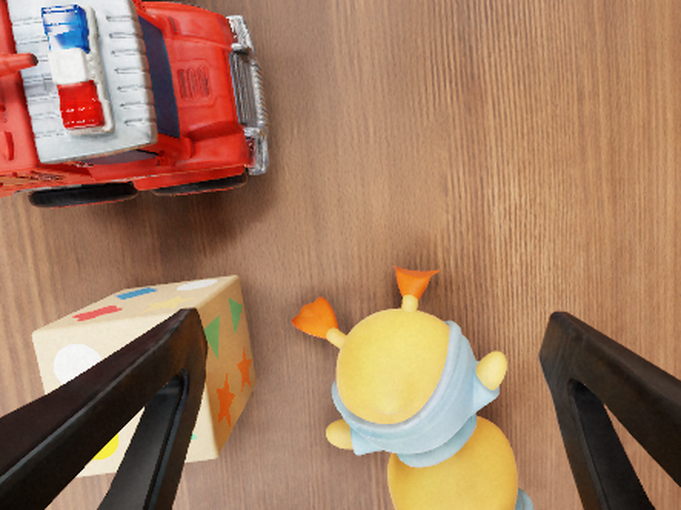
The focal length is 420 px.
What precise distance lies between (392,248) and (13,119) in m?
0.127

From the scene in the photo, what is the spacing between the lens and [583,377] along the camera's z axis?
0.079 m

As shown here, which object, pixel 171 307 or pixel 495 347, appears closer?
pixel 171 307

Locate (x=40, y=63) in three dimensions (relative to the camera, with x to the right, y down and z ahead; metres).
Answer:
(-0.072, -0.047, 0.106)

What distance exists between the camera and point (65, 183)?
138 millimetres

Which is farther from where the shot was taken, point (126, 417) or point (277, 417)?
point (277, 417)

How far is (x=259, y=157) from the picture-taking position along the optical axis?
0.488 ft

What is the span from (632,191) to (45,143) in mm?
206

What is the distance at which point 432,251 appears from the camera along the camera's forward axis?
0.578ft

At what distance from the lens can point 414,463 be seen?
6.05 inches

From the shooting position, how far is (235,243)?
0.181 metres

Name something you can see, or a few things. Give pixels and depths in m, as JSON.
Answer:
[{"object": "red toy fire truck", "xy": [13, 96], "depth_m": 0.108}]

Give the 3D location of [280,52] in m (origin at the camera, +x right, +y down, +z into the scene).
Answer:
(-0.023, -0.082, 0.165)

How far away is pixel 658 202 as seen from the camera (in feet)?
0.543

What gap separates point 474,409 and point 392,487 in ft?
0.156

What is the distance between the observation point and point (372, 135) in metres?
0.169

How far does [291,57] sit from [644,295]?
182mm

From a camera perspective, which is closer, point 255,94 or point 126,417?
point 126,417
